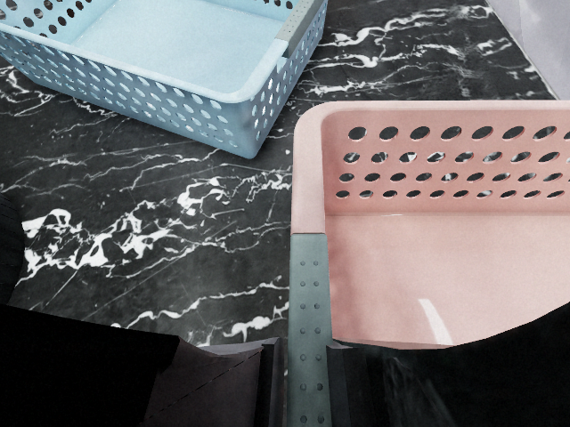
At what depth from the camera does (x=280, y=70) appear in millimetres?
216

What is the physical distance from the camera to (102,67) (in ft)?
0.644

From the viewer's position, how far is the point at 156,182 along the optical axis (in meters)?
0.241

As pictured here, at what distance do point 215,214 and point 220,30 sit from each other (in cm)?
23.8

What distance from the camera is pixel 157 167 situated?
0.246m

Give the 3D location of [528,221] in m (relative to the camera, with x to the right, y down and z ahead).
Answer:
(0.166, 0.005, 0.166)

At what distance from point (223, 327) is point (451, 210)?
18.4 cm

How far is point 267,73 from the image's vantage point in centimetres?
17.0

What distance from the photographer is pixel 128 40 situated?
0.311 meters

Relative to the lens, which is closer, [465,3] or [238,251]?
[238,251]

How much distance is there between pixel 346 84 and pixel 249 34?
135 mm

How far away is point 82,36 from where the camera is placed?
1.040 ft

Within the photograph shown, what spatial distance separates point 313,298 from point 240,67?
292mm

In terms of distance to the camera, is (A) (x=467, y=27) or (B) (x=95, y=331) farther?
(A) (x=467, y=27)

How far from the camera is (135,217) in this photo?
229 mm

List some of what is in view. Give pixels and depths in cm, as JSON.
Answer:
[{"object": "pink basket", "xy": [482, 259], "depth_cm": 15.4}]

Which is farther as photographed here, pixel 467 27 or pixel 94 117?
pixel 467 27

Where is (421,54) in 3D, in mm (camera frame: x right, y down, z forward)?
(157, -182, 285)
